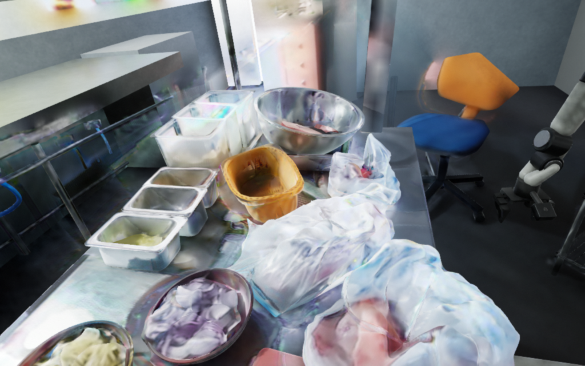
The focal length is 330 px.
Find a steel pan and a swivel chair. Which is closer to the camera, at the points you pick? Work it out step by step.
Steel pan: pixel (167, 226), depth ≈ 68.5 cm
Swivel chair: pixel (449, 133), depth ≈ 176.0 cm
Depths: 68.5 < 176.0
Answer: steel pan
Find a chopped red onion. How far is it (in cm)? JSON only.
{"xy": [201, 311], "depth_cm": 51.2}
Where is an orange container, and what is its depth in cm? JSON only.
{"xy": [263, 186], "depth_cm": 85.5}
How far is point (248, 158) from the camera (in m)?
0.880
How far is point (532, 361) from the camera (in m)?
1.004
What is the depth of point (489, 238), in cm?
171.4
